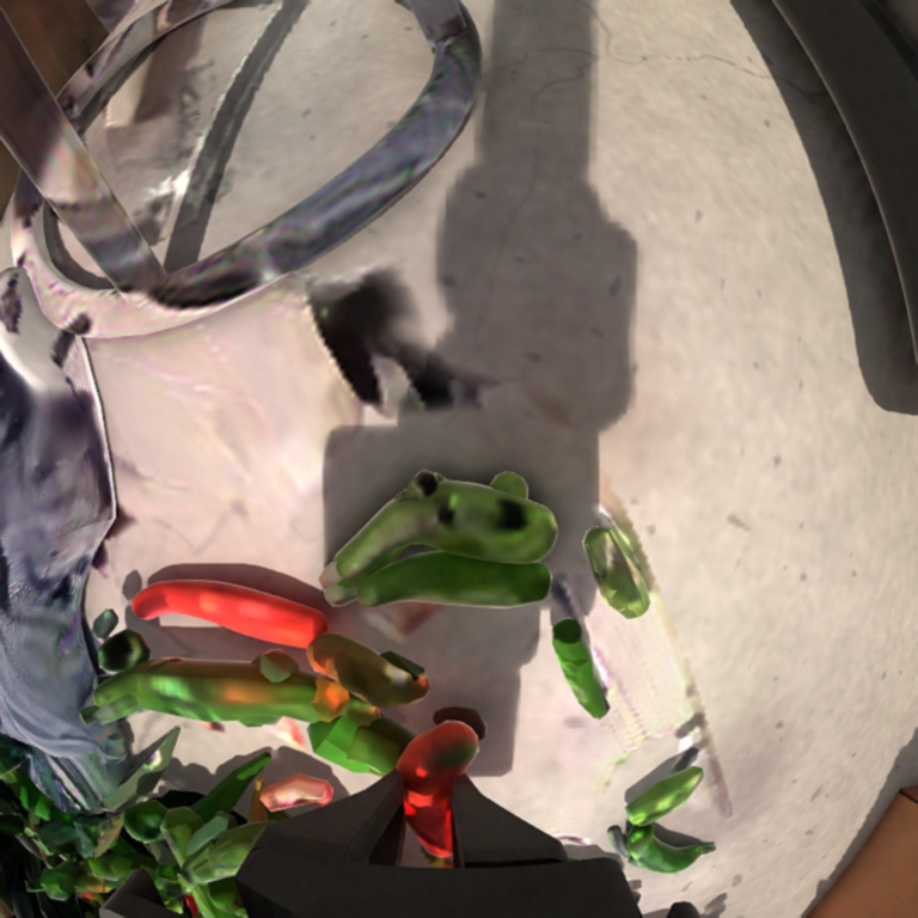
Q1. The distance from the gripper fingertips to the loose green pepper near 447,505 is what?
[A] 9.7 centimeters
[B] 5.6 centimeters
A1. [A] 9.7 centimeters

